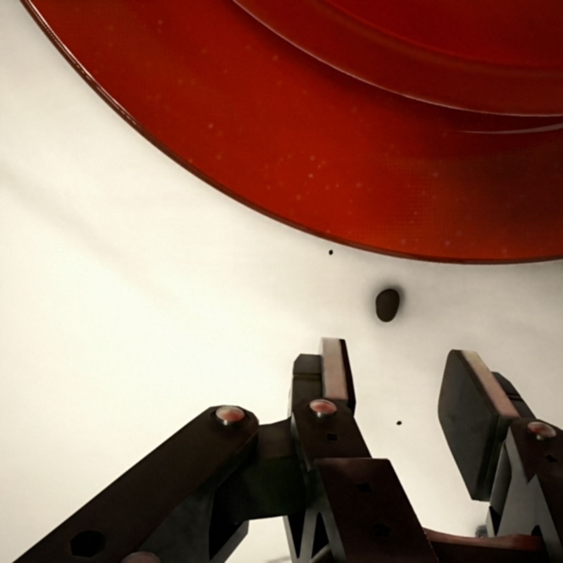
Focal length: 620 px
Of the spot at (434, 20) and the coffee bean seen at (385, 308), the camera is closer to the spot at (434, 20).
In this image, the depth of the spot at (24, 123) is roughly eighteen centimetres.
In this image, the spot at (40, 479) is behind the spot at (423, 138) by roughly nine centimetres.
